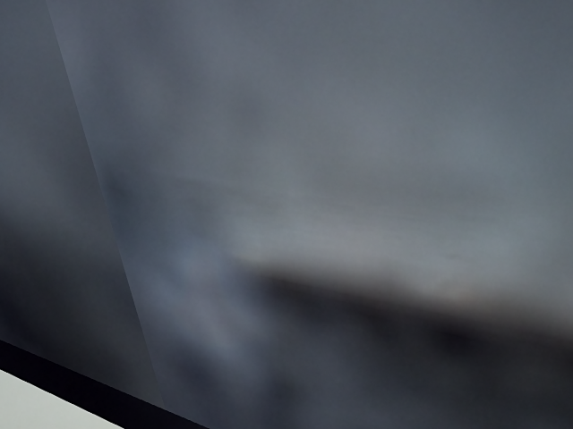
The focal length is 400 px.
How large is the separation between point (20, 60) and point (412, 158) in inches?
41.30

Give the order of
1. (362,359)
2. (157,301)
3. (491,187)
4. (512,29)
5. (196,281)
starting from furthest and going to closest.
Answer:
(157,301) > (196,281) > (362,359) > (491,187) > (512,29)

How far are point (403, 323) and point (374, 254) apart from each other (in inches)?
6.90

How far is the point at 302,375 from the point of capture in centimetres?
109.5

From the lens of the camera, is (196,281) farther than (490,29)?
Yes

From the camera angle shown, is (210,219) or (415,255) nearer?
(415,255)

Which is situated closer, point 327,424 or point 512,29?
point 512,29

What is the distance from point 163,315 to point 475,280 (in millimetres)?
927

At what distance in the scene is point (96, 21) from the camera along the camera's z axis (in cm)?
90.5

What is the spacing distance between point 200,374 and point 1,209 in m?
0.932

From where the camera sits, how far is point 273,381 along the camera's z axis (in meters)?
1.160

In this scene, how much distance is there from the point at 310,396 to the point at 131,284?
649mm

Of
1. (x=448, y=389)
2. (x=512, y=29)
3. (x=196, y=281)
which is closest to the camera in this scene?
(x=512, y=29)

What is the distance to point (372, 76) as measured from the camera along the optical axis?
69.2 centimetres

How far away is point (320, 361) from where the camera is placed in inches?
40.97

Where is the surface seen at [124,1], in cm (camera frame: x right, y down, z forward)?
(-34.5, -45.4, 85.0)

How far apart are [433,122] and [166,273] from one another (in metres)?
0.843

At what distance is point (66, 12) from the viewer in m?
0.932

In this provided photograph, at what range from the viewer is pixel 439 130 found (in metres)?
0.680

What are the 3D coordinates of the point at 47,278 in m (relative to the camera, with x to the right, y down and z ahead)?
(-0.900, 0.241, 1.503)

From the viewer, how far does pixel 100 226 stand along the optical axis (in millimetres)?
1218

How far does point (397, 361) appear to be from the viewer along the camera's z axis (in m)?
0.928

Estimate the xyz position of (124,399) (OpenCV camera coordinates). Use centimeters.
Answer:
(-64.1, 73.4, 157.8)
